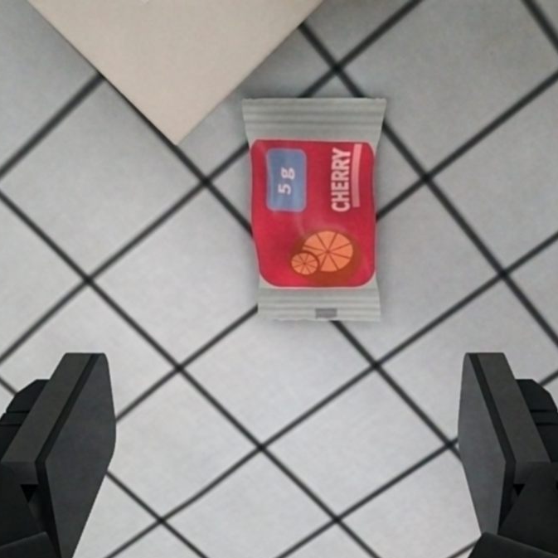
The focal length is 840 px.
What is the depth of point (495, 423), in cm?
13.3
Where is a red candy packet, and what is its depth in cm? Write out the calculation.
Location: (330, 158)
Endpoints: (313, 97), (313, 320)
Size in the image = 320 − 97 = 223 px
True size ≈ 6.4 cm
Depth = focal length × true size ÷ size in the image = 840 × 6.4 ÷ 223 = 24.1 cm
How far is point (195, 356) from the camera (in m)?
0.26
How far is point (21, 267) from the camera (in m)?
0.25
